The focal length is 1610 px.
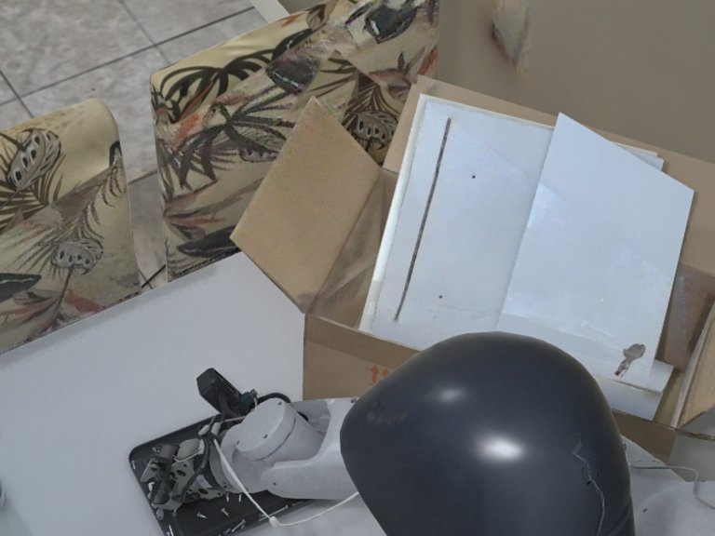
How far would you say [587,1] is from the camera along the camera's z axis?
2572 mm

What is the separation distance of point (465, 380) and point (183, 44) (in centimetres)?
264.9

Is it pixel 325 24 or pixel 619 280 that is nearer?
pixel 619 280

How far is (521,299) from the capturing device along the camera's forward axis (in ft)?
6.63

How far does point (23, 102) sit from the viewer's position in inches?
137.42

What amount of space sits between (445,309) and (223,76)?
46.0cm

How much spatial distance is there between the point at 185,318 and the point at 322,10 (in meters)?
0.48

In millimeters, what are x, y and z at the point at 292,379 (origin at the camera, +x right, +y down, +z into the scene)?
(-86, 147, 2133)

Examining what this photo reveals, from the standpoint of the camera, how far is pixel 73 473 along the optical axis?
6.653 ft

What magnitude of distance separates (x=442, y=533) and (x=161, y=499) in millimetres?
922

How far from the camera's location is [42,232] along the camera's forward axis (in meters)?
2.19

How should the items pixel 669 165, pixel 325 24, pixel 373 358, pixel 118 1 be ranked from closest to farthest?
1. pixel 373 358
2. pixel 669 165
3. pixel 325 24
4. pixel 118 1

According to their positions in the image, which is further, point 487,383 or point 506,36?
point 506,36

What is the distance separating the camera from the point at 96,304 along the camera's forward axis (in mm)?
2324

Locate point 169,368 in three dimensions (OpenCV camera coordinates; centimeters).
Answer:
(-24.9, 13.4, 213.5)

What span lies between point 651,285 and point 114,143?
0.73 metres

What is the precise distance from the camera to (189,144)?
223.2 centimetres

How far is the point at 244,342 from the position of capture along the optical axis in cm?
216.7

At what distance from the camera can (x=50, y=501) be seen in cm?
200.1

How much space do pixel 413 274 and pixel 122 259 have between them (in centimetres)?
49.7

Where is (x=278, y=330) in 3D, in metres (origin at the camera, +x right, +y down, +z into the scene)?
(-0.107, 0.085, 2.182)

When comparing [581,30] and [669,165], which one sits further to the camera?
[581,30]

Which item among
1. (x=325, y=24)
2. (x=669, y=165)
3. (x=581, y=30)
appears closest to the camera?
(x=669, y=165)
